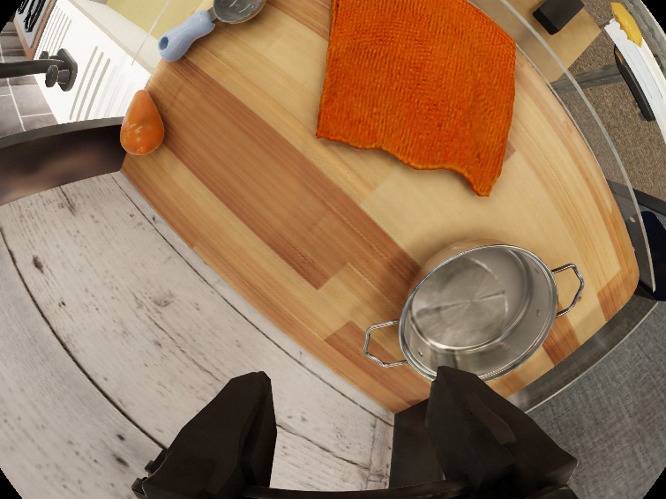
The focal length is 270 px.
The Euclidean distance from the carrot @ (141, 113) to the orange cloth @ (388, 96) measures fifteen centimetres.
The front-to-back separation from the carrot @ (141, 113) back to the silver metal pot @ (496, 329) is three centimetres.
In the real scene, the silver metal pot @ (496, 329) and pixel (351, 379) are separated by twelve centimetres, point to point.
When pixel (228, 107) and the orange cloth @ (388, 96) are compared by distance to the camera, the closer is the orange cloth @ (388, 96).
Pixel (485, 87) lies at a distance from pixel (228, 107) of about fourteen centimetres.
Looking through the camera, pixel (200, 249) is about nineteen centimetres away.
